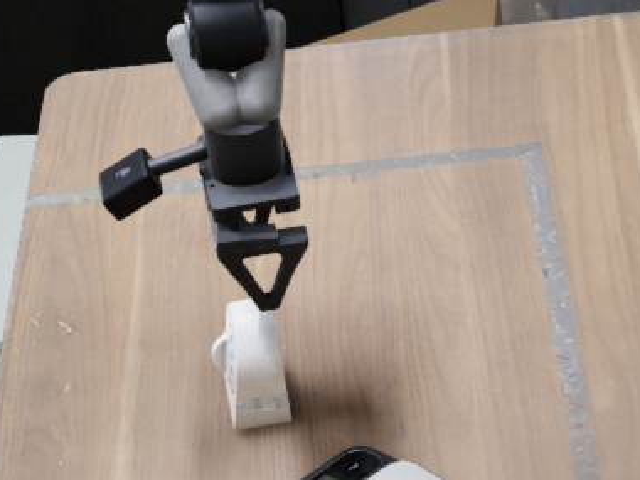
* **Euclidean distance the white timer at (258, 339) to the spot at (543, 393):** 0.23 metres.
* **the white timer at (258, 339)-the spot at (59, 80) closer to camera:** The white timer at (258, 339).
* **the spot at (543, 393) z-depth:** 1.78 metres.
